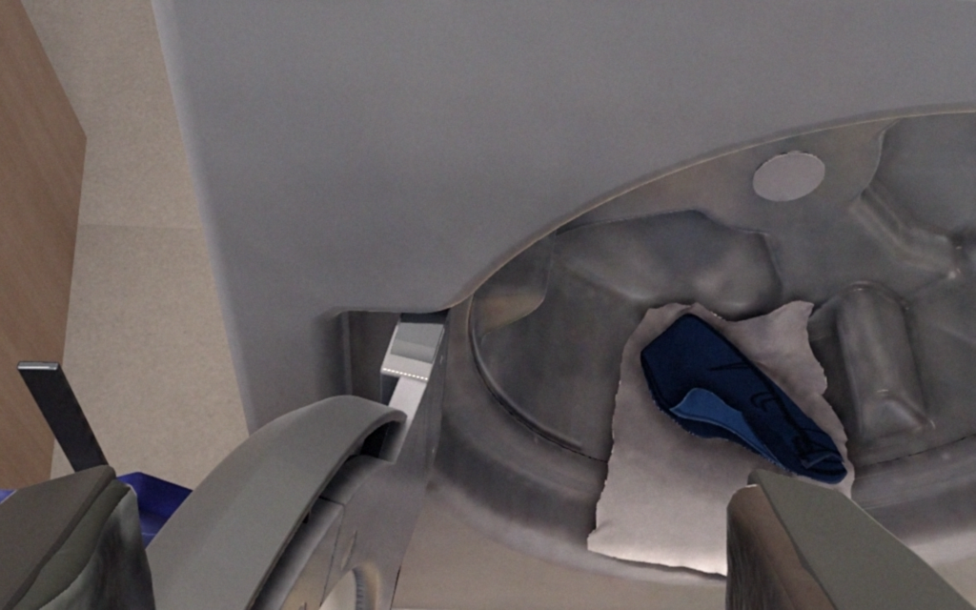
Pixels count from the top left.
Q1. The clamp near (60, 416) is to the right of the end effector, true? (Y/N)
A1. N

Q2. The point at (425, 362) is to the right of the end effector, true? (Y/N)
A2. N

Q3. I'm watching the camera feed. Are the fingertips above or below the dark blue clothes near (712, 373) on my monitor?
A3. In the shot, the fingertips are below the dark blue clothes near (712, 373).

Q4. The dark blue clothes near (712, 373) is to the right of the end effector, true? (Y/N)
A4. Y

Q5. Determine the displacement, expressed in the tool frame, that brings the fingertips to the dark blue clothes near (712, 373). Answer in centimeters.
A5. Move the gripper 10.3 cm right, 14.8 cm down and 31.9 cm forward.

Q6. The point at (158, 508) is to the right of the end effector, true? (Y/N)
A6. N

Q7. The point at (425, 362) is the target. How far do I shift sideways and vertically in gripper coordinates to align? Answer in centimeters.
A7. To line the gripper up with the point at (425, 362) in its own frame, it should move 1.1 cm left and 6.0 cm down.

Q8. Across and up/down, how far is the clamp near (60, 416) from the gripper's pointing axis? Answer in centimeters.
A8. To center the clamp near (60, 416) on the tool axis, the gripper moves 12.9 cm left and 10.3 cm down.

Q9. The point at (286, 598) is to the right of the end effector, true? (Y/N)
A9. N

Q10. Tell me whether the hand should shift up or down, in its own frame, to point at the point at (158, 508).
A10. In the end effector's frame, pointing straight at the point at (158, 508) requires the gripper to move down.

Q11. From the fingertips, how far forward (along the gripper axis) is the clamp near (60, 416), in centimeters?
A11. Around 20.3 cm forward.

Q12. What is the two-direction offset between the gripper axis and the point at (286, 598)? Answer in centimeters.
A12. The sideways and vertical offset from the gripper's axis to the point at (286, 598) is 2.9 cm left and 5.5 cm down.

